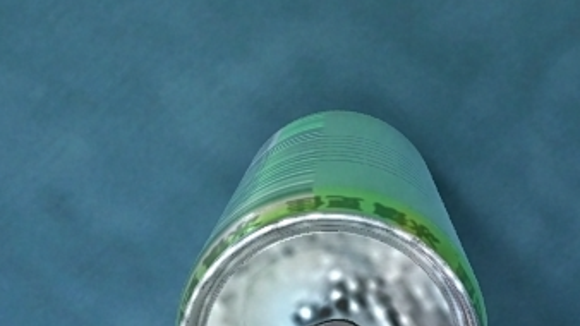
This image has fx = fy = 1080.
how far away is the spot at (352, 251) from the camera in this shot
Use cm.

18.8

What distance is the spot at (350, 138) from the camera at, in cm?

26.0

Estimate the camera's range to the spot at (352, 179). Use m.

0.204

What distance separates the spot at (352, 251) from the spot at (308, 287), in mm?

10

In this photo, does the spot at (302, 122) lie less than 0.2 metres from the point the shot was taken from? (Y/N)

N.

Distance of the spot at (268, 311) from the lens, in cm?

19.1

